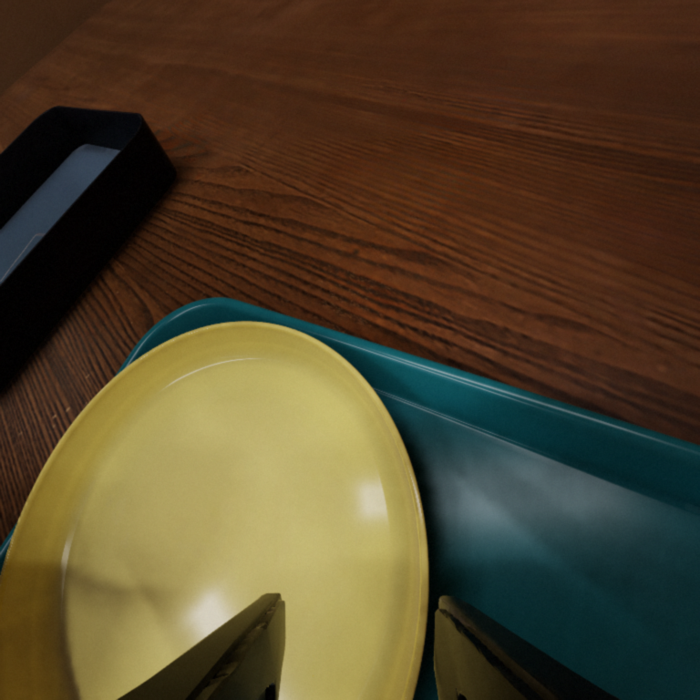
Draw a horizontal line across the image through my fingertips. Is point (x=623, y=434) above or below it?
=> Above
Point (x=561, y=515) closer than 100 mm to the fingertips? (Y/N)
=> Y
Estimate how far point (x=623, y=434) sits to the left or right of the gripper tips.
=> Right: 84 mm
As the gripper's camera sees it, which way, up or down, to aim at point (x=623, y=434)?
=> Up
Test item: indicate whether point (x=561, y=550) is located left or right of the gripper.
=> Right
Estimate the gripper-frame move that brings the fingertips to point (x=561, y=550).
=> Right: 68 mm / down: 10 mm / forward: 45 mm
